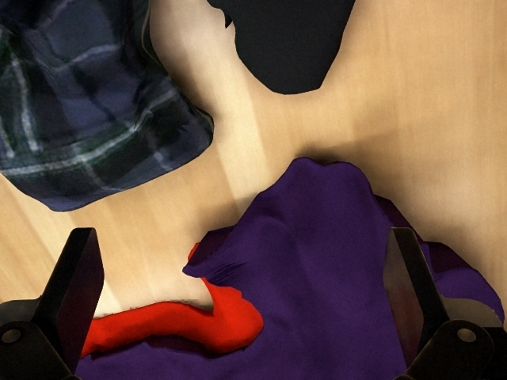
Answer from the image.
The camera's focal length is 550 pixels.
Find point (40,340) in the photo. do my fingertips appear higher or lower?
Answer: higher
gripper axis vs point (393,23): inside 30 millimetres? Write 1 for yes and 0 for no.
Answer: 0
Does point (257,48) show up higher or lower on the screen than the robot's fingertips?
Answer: higher
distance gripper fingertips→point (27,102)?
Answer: about 137 millimetres
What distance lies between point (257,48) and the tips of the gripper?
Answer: about 114 millimetres
